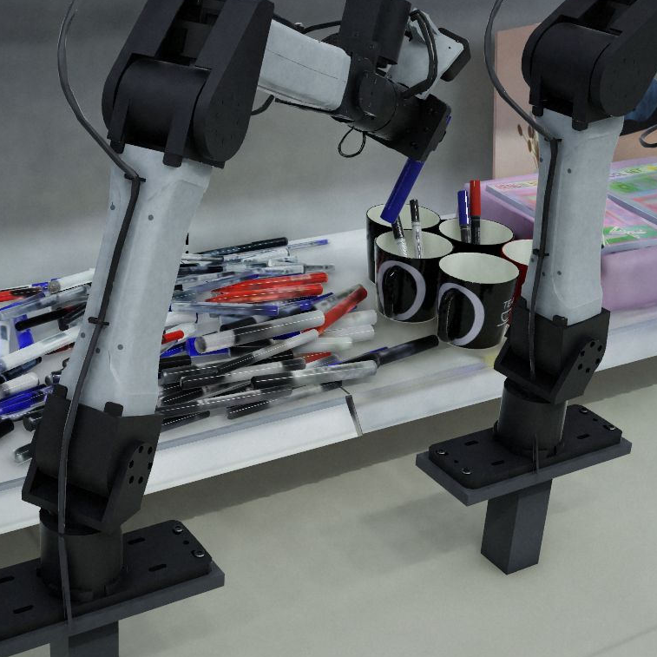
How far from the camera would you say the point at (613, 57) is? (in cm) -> about 97 centimeters
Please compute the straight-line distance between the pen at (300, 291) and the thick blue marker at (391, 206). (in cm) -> about 17 centimeters
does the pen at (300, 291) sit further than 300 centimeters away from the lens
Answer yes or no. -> no
